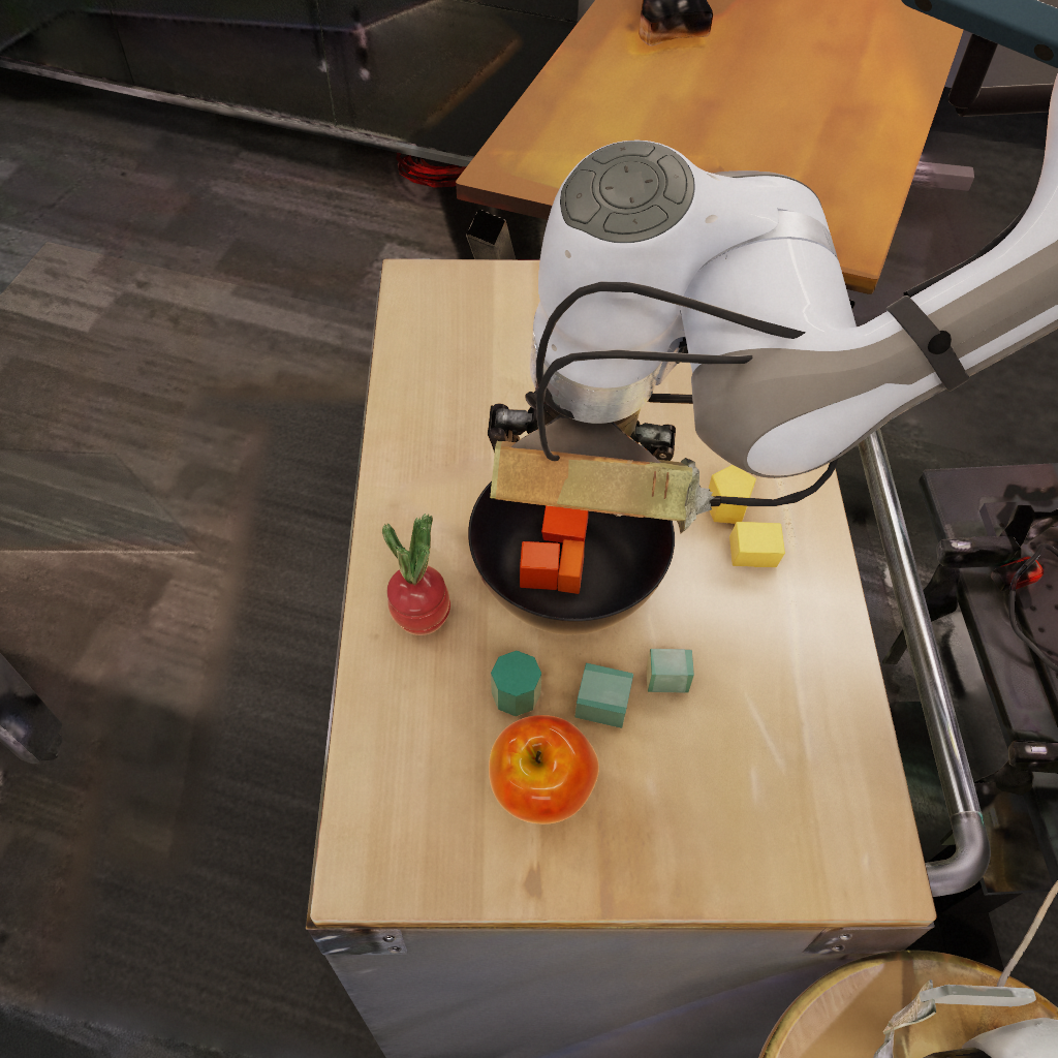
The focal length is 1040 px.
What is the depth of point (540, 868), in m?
0.765
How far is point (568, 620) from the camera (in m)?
0.811
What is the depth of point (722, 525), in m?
0.947
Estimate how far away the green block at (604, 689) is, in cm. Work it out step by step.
Physical span ≈ 4.4 cm
Opposite edges: (597, 723), (609, 668)
Span in pixels = √((609 - 597)² + (723 - 668)²) = 56 px
Distance = focal length · physical span / span in pixels = 1040 · 4.4 / 56 = 81.7 cm
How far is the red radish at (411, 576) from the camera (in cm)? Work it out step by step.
Physical span ≈ 4.1 cm
Opposite edges: (388, 582), (438, 571)
Span in pixels = √((438 - 388)² + (582 - 571)²) = 51 px
Distance = focal length · physical span / span in pixels = 1040 · 4.1 / 51 = 83.6 cm
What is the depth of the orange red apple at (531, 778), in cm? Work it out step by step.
Physical span ≈ 7.6 cm
Opposite edges: (503, 807), (580, 730)
Span in pixels = √((580 - 503)² + (807 - 730)²) = 109 px
Distance = focal length · physical span / span in pixels = 1040 · 7.6 / 109 = 72.5 cm
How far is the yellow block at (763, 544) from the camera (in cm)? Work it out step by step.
Physical span ≈ 4.8 cm
Opposite edges: (730, 544), (784, 544)
Span in pixels = 784 - 730 = 54 px
Distance = focal length · physical span / span in pixels = 1040 · 4.8 / 54 = 92.4 cm
